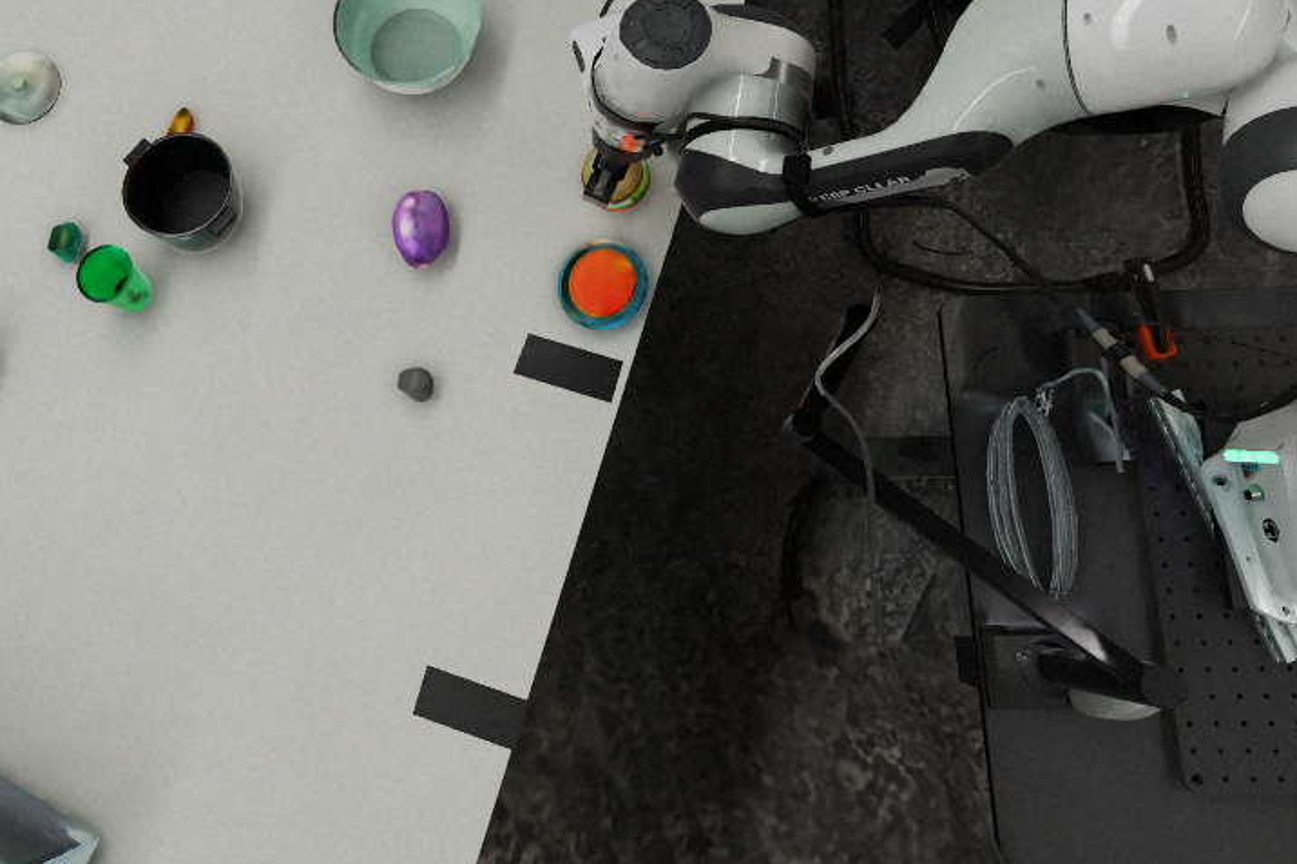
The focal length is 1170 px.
Query: need width of the blue saucer at (611, 245)
Roughly is fine. Use a full sentence.
Result: To fit around the blue saucer at (611, 245), the fingers should spread 10 cm.
Query: Set the gripper width for the black pot at (191, 194): how wide is it? Roughly is fine. Use a full sentence.
Result: The black pot at (191, 194) has a width of 12 cm.
